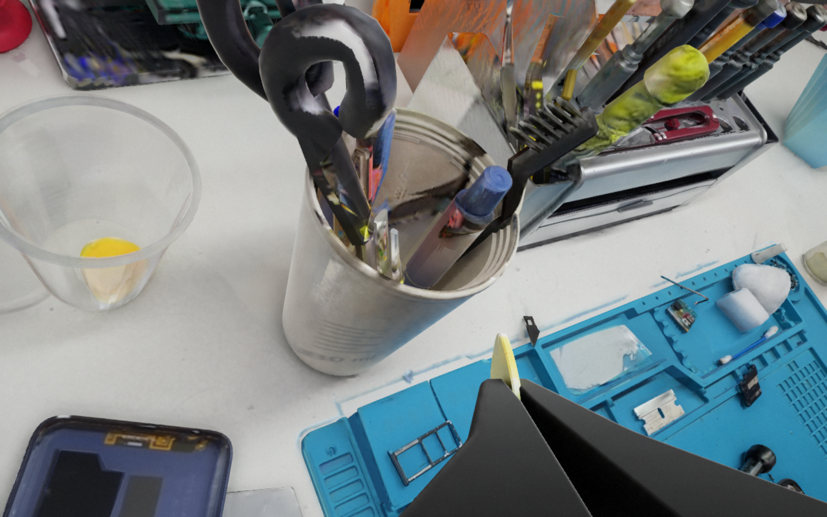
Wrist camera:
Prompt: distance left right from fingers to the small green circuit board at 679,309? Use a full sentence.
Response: The off-center distance of the small green circuit board at 679,309 from the gripper centerline is 17.6cm right.

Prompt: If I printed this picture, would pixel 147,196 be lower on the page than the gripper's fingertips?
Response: Nope.

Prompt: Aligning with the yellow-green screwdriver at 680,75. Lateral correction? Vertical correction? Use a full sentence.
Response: The alignment correction needed for the yellow-green screwdriver at 680,75 in the end effector's frame is 9.9cm right and 5.1cm up.

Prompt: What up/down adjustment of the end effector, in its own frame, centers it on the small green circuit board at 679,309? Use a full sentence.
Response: In the gripper frame, the vertical correction needed to align with the small green circuit board at 679,309 is 11.1cm down.

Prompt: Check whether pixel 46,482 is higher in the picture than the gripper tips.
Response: Nope.

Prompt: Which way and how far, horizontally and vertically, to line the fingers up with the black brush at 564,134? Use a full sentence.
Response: Depth aside, aligning with the black brush at 564,134 needs a move of 4.4cm right and 3.0cm up.

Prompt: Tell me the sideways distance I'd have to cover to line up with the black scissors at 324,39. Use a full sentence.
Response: The lateral shift required before the jaws line up with the black scissors at 324,39 is 3.8cm left.

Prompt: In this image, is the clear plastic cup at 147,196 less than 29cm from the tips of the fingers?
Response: Yep

